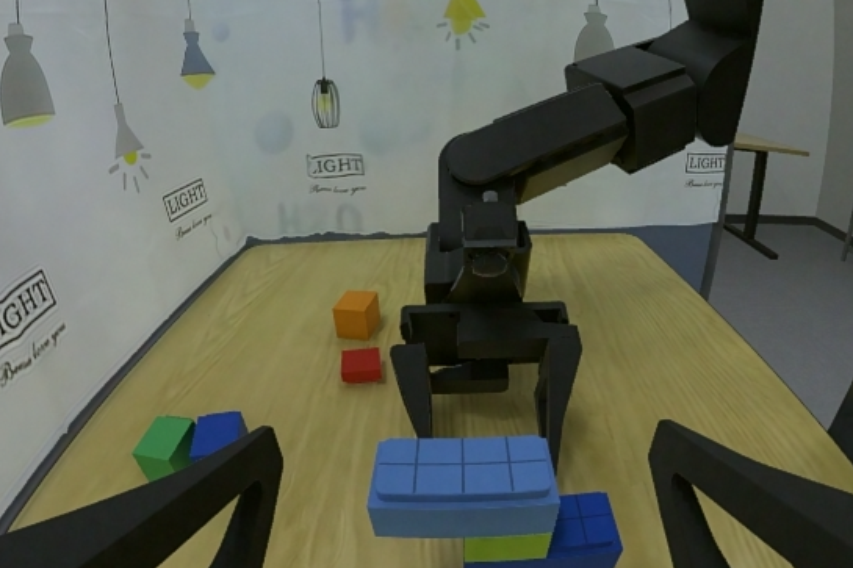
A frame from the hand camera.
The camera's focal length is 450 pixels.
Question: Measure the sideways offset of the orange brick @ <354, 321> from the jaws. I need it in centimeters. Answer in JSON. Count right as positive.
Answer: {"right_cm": -9.3}

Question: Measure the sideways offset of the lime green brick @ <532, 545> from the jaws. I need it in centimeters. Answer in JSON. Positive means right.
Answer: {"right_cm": 2.6}

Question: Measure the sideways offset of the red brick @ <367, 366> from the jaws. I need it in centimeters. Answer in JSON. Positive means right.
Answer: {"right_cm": -7.2}

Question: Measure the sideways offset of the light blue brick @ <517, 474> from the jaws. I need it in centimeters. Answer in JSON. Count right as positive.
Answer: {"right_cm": 1.8}

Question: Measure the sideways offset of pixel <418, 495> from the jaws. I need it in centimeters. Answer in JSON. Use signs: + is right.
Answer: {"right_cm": -1.4}

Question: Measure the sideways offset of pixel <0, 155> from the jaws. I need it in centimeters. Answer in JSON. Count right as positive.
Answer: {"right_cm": -34.4}

